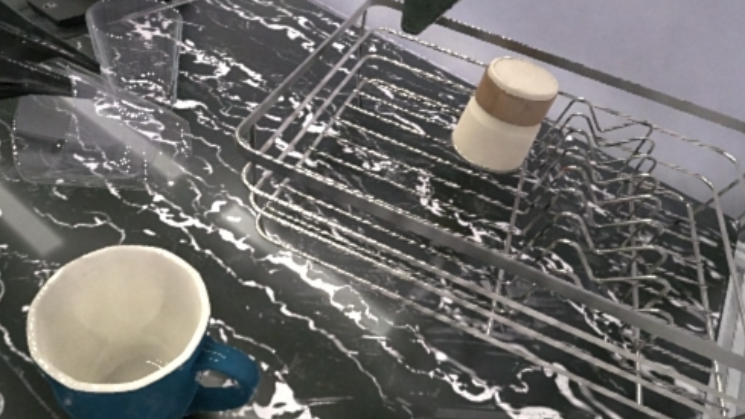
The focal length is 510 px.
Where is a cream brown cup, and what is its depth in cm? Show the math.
Pixel: (524, 92)
Edges: (478, 167), (530, 62)
Apparent span = sqrt((530 - 478)**2 + (167 - 62)**2) = 117 px
Actual span ~ 10.8 cm
Depth = focal length * actual span / apparent span = 510 * 10.8 / 117 = 47.1 cm
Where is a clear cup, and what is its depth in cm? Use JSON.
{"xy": [75, 128], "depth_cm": 23.0}
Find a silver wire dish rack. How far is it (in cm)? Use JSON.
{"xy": [447, 238], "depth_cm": 30.9}
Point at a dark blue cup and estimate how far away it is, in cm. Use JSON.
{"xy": [140, 326], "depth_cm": 32.6}
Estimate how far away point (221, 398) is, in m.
0.290
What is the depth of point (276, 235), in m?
0.439
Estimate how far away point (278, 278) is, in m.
0.408
